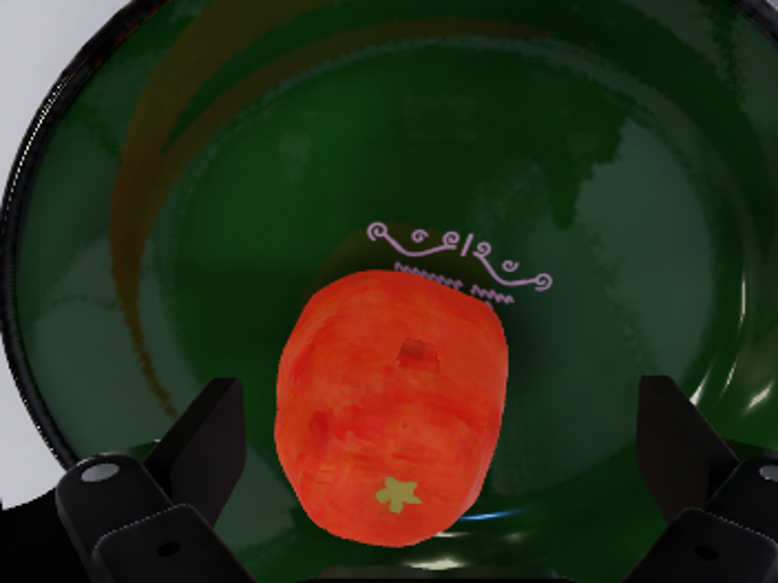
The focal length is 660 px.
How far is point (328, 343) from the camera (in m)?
0.16
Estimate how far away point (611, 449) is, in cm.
21.9
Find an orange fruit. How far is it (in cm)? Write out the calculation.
Position in the image: (374, 369)
Edge pixels: (371, 542), (405, 271)
Apparent span = √((405 − 371)² + (542 − 271)²) = 273 px
Physical span ≈ 6.9 cm
Depth = focal length × physical span ÷ apparent span = 660 × 6.9 ÷ 273 = 16.7 cm
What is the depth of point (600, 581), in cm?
21.6
